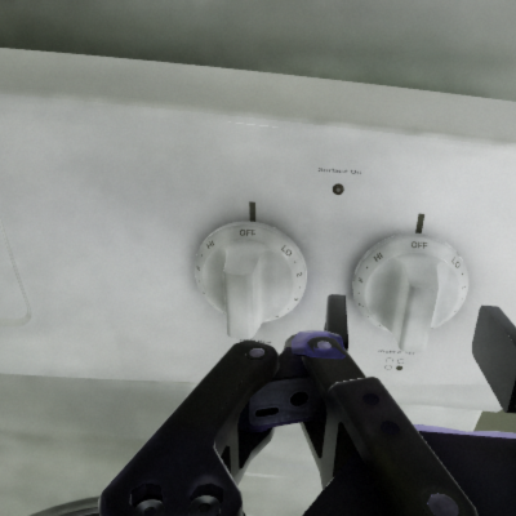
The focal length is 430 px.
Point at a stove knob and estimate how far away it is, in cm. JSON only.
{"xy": [247, 272], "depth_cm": 16.9}
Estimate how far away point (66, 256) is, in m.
0.206
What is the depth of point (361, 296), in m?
0.196
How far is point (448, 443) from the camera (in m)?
0.093
